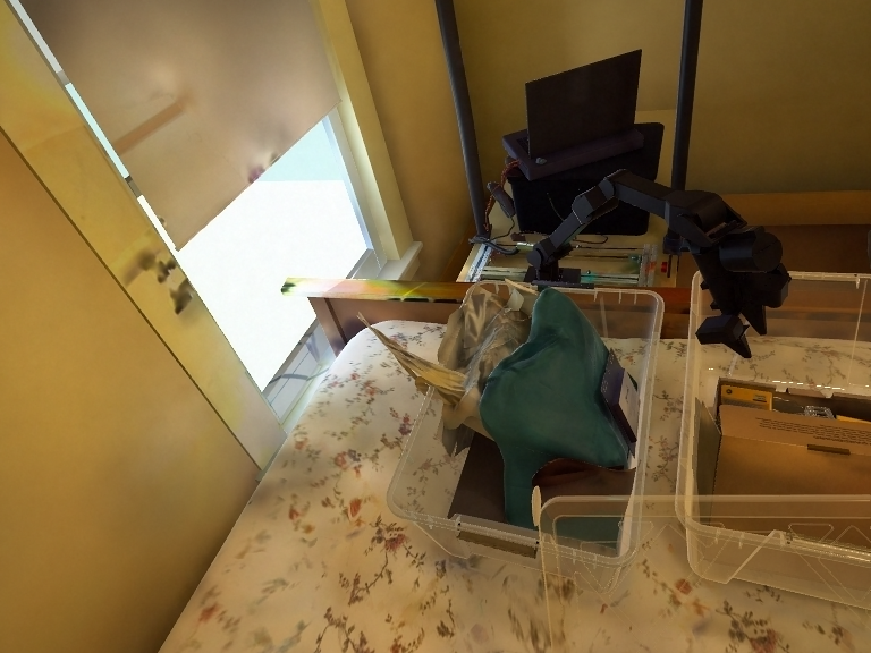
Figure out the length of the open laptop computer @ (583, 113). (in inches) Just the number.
16
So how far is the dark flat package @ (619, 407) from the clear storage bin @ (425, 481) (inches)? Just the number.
15
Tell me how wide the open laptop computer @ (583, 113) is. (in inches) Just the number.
11
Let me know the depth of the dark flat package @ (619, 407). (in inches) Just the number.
38
